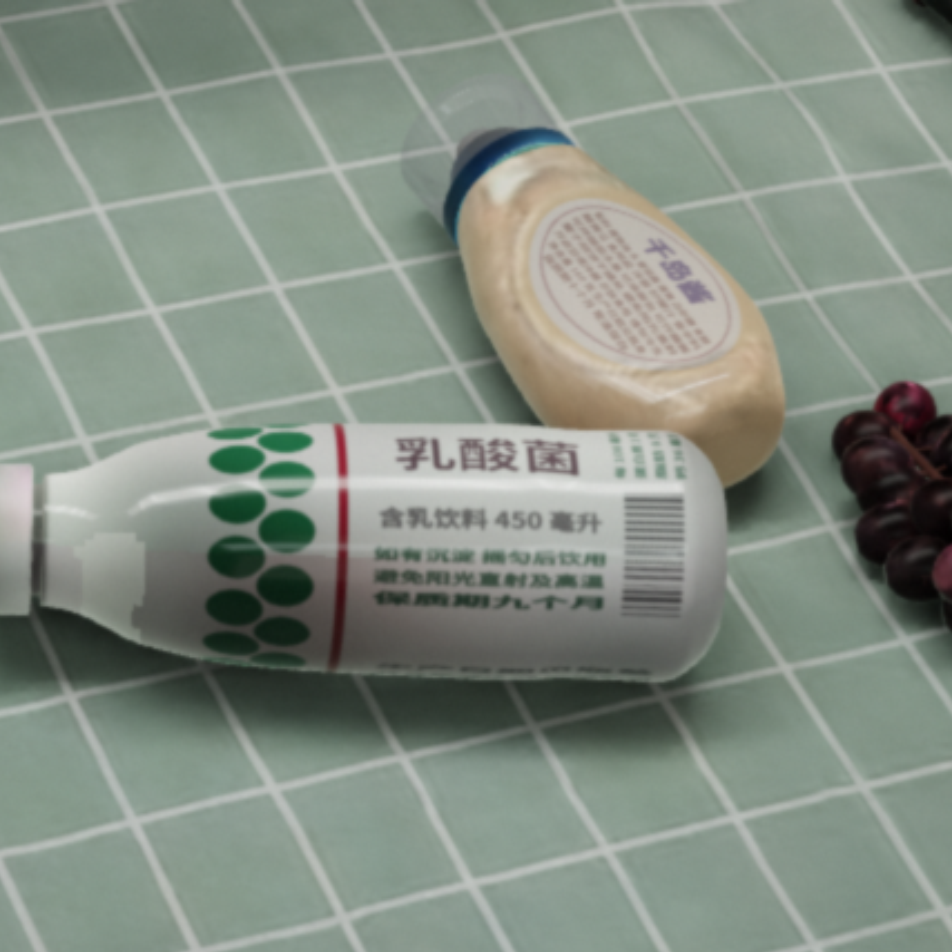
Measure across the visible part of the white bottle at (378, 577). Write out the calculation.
True span ≈ 6.7 cm
Opposite edges: (377, 673), (380, 423)
Span in pixels = √((380 − 377)² + (673 − 423)²) = 250 px
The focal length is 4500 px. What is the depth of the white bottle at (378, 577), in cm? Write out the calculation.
Distance from the camera = focal length × true span ÷ span in pixels = 4500 × 6.7 ÷ 250 = 120.6 cm
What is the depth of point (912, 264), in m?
1.403
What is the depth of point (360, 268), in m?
1.361
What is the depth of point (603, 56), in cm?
145.1
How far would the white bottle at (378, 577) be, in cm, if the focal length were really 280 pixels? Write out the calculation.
Distance from the camera = focal length × true span ÷ span in pixels = 280 × 6.7 ÷ 250 = 7.5 cm
